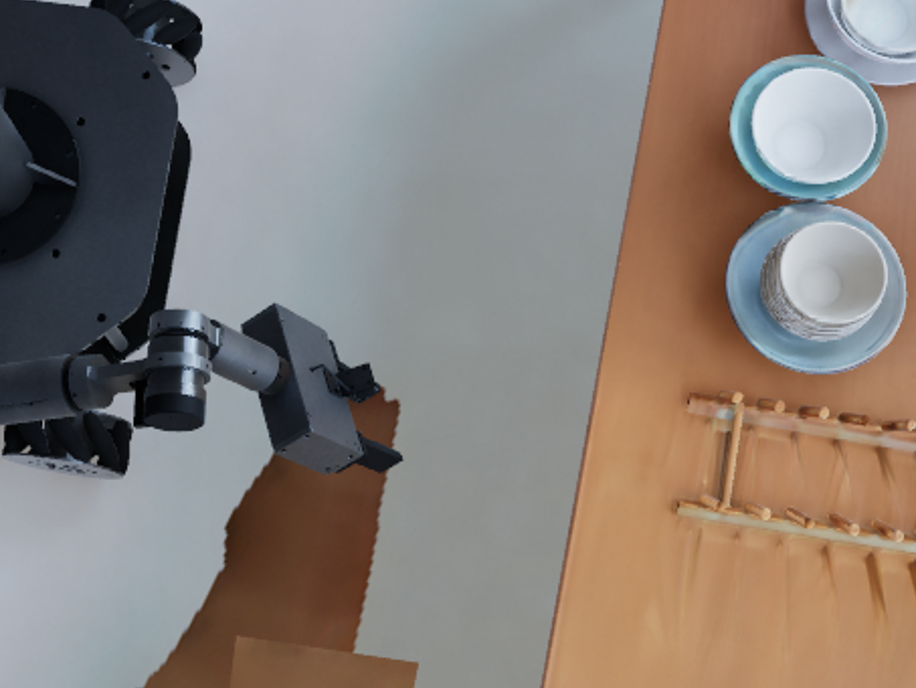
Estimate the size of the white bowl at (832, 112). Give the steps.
Real size ≈ 11.3 cm
Edges: (752, 126), (875, 126)
Apparent size = 875 - 752 = 123 px
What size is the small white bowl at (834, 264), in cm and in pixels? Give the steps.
Real size ≈ 9.6 cm
Edges: (778, 272), (887, 272)
Apparent size = 887 - 778 = 109 px
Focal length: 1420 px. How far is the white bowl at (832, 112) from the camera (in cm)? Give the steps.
Depth = focal length * real size / apparent size = 1420 * 11.3 / 123 = 130.5 cm
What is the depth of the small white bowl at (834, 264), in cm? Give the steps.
Depth = focal length * real size / apparent size = 1420 * 9.6 / 109 = 125.1 cm
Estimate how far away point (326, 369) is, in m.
1.309
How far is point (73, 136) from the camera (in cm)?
192.0
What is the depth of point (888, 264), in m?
1.358
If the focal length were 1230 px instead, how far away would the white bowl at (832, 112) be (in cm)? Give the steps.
Depth = focal length * real size / apparent size = 1230 * 11.3 / 123 = 113.0 cm
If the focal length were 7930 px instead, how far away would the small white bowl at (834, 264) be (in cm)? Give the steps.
Depth = focal length * real size / apparent size = 7930 * 9.6 / 109 = 698.4 cm
